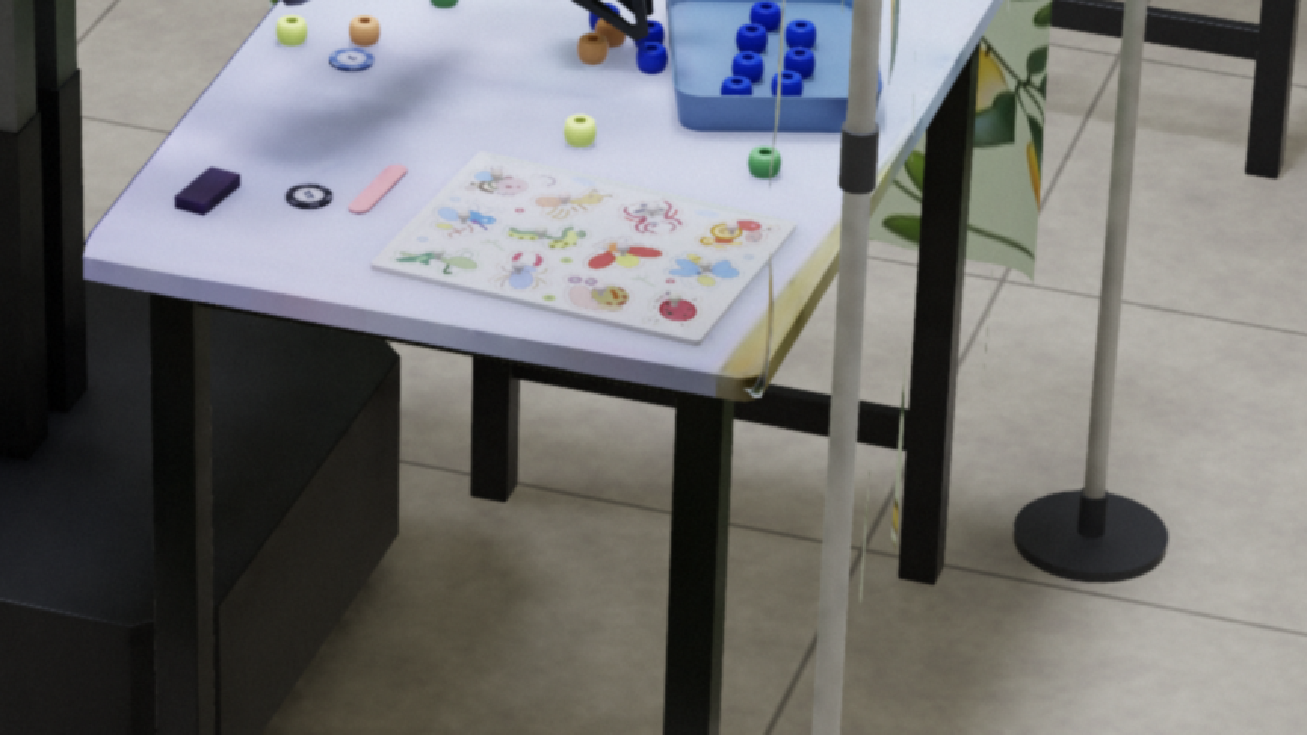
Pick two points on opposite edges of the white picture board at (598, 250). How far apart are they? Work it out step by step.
Real size ≈ 29.1 cm
Edge pixels: (421, 210), (750, 285)
Size in pixels = √((750 - 421)² + (285 - 210)²) = 337 px
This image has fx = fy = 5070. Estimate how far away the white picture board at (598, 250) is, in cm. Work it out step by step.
Distance = focal length × real size / size in pixels = 5070 × 29.1 / 337 = 437.8 cm
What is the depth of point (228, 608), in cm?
464.5
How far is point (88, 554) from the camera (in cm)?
468.1
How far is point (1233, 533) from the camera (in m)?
5.27
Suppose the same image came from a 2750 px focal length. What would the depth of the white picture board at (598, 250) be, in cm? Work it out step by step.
Distance = focal length × real size / size in pixels = 2750 × 29.1 / 337 = 237.5 cm
